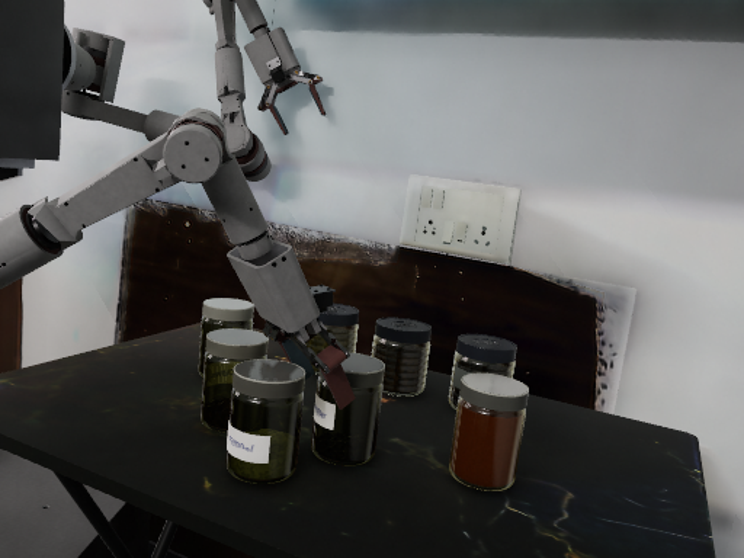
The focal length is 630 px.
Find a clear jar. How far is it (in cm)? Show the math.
Pixel: (409, 372)
Edges: (394, 394), (401, 343)
Span in pixels = sqrt((401 - 394)^2 + (394 - 343)^2) = 51 px
True span ≈ 8.2 cm
Distance = focal length * true span / span in pixels = 630 * 8.2 / 51 = 101.3 cm
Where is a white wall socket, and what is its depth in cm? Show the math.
Pixel: (496, 208)
Edges: (404, 210), (515, 226)
Span in pixels = sqrt((515 - 404)^2 + (226 - 210)^2) = 112 px
True span ≈ 22.5 cm
Distance = focal length * true span / span in pixels = 630 * 22.5 / 112 = 126.6 cm
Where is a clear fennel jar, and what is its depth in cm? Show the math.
Pixel: (252, 458)
Edges: (260, 483), (266, 399)
Span in pixels = sqrt((266 - 260)^2 + (483 - 399)^2) = 84 px
True span ≈ 9.1 cm
Distance = focal length * true span / span in pixels = 630 * 9.1 / 84 = 68.2 cm
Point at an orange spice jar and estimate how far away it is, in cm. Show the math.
Pixel: (480, 451)
Edges: (478, 489), (491, 410)
Span in pixels = sqrt((491 - 478)^2 + (489 - 410)^2) = 80 px
True span ≈ 9.2 cm
Distance = focal length * true span / span in pixels = 630 * 9.2 / 80 = 72.5 cm
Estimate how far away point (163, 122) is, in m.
1.237
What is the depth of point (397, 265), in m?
1.300
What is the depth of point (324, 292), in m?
0.683
